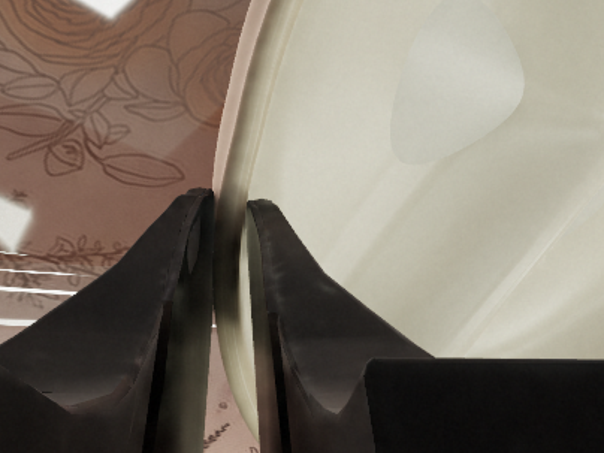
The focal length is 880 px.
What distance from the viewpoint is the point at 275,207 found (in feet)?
0.451

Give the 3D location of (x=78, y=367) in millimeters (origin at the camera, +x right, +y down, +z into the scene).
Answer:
(-19, 12, 74)

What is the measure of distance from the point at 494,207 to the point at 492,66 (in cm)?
3.0

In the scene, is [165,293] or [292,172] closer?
[165,293]

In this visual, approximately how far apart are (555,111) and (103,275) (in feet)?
0.396

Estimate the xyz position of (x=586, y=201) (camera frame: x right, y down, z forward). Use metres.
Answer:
(0.061, -0.006, 0.193)

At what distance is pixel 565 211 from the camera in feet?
0.630

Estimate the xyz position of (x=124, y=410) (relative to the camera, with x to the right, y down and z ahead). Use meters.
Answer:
(-0.014, 0.014, 0.068)

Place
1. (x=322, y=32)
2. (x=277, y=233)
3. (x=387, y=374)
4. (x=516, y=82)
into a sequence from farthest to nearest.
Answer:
(x=516, y=82) → (x=322, y=32) → (x=277, y=233) → (x=387, y=374)

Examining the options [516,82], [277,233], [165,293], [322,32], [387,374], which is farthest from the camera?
[516,82]

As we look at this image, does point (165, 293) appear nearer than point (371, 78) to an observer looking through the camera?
Yes

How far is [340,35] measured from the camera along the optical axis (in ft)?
0.540

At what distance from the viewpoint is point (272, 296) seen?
99 millimetres

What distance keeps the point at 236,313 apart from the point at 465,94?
0.241ft

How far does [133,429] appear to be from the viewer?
3.02 inches

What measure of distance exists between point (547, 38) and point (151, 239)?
0.339 ft

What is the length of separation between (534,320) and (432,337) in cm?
7.0

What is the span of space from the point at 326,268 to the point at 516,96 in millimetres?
54

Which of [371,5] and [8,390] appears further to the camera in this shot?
[371,5]

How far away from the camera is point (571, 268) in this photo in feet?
0.825

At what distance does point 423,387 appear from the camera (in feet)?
0.115

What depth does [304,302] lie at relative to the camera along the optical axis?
97 mm

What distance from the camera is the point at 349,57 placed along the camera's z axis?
0.169 metres
